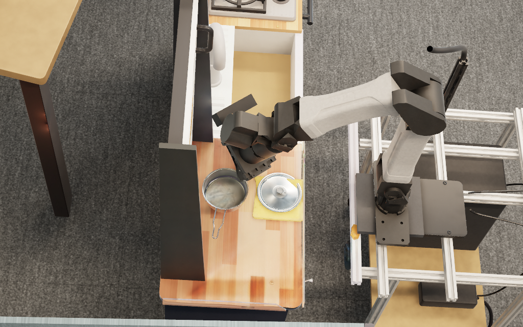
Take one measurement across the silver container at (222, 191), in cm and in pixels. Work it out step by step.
Actual size ≈ 8.0 cm
Opposite edges: (202, 187), (233, 211)
Apparent size = √((233 - 202)² + (211 - 187)²) = 39 px
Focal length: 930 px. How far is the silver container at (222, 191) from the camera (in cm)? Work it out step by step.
Depth = focal length × actual size / apparent size = 930 × 8.0 / 39 = 190.8 cm
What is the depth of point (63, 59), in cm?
275.9
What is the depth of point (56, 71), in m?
2.74
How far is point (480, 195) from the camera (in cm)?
207.3
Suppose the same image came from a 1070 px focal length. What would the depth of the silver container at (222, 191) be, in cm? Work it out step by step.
Depth = focal length × actual size / apparent size = 1070 × 8.0 / 39 = 219.5 cm
